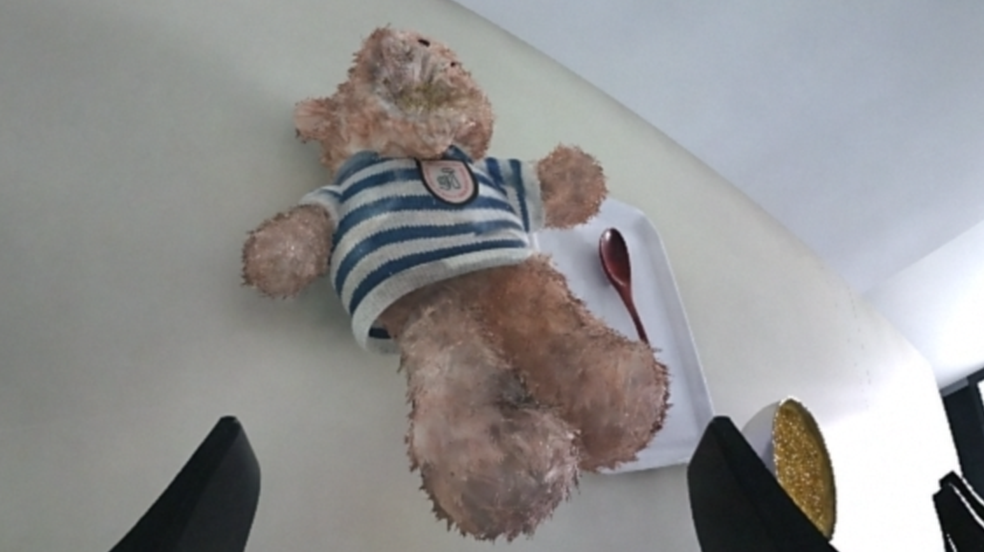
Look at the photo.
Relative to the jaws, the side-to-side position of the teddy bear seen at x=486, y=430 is 5 millimeters right.
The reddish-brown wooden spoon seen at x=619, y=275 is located 382 millimeters from the end effector's fingertips.
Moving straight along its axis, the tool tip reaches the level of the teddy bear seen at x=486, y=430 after 42 millimeters.
